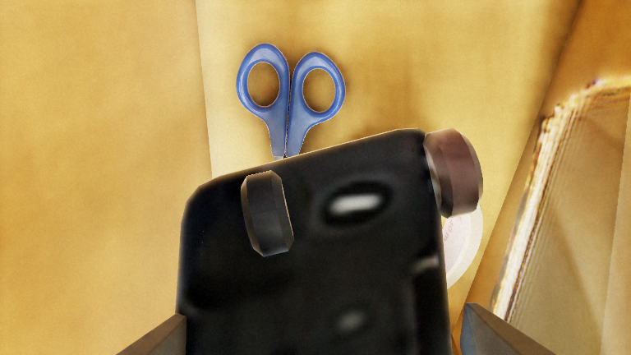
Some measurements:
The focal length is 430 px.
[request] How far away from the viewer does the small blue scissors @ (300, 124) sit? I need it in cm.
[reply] 21.3
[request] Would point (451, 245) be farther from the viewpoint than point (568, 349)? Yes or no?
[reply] yes
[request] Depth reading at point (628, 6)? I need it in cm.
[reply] 16.2
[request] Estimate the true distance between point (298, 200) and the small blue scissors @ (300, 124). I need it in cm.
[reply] 11.5
